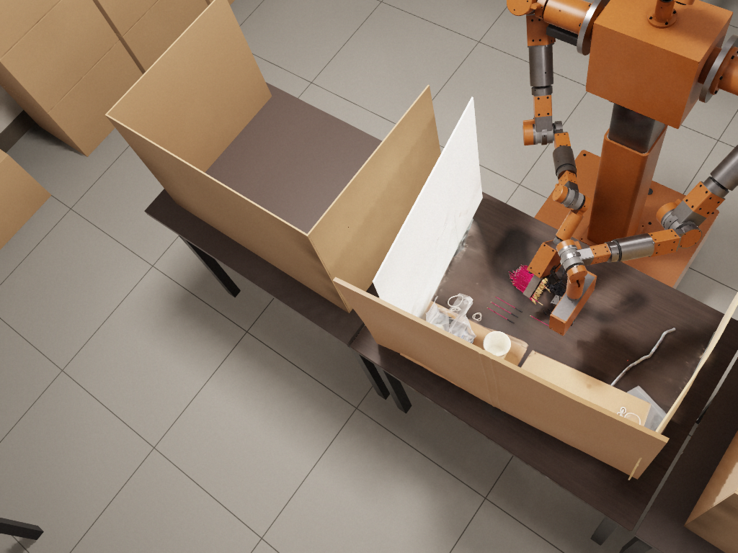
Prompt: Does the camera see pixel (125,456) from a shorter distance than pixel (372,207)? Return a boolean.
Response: false

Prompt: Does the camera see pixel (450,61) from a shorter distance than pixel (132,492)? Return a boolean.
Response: false

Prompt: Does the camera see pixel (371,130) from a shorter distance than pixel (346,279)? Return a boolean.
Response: false

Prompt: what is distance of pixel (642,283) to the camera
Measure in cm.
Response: approx. 214 centimetres

